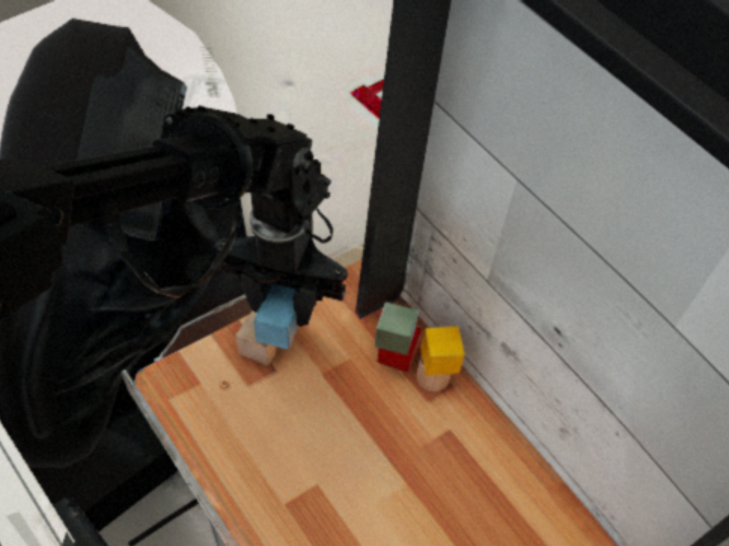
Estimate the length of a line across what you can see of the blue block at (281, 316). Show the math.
Actual size: about 3.1 cm
Edges: (257, 311), (296, 320)
Size in pixels = sqrt((296 - 257)^2 + (320 - 311)^2) = 40 px
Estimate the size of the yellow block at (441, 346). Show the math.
Actual size: about 3.9 cm
Edges: (440, 328), (444, 374)
Size in pixels = sqrt((444 - 440)^2 + (374 - 328)^2) = 46 px
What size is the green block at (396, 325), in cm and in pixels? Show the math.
Actual size: about 3.8 cm
Edges: (390, 350), (402, 306)
Size in pixels = sqrt((402 - 390)^2 + (350 - 306)^2) = 46 px
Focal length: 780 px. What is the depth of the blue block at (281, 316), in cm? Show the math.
Distance from the camera = focal length * actual size / size in pixels = 780 * 3.1 / 40 = 60.5 cm
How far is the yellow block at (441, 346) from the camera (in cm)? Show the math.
Distance from the camera = focal length * actual size / size in pixels = 780 * 3.9 / 46 = 66.1 cm
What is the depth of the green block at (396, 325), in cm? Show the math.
Distance from the camera = focal length * actual size / size in pixels = 780 * 3.8 / 46 = 64.4 cm
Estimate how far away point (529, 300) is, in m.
0.559
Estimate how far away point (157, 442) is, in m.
1.087
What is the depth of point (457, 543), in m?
0.606
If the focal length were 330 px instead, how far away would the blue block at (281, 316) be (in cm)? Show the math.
Distance from the camera = focal length * actual size / size in pixels = 330 * 3.1 / 40 = 25.6 cm
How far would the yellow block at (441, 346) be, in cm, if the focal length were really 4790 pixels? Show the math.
Distance from the camera = focal length * actual size / size in pixels = 4790 * 3.9 / 46 = 406.1 cm
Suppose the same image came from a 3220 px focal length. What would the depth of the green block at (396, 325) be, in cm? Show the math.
Distance from the camera = focal length * actual size / size in pixels = 3220 * 3.8 / 46 = 266.0 cm
